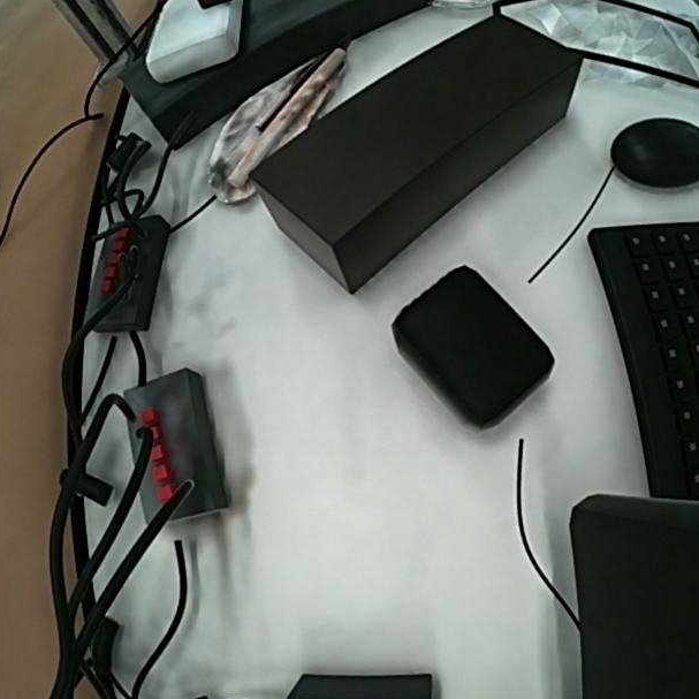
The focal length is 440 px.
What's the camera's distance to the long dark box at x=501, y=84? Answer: 23.1 cm
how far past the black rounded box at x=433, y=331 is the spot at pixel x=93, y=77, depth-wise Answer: 17.3 cm
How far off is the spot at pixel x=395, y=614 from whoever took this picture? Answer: 22.1 cm
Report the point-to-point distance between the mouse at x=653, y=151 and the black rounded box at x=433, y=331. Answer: 22.0 cm
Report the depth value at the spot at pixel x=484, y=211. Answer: 28.0 cm
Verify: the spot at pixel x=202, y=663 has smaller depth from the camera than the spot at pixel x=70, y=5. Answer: yes
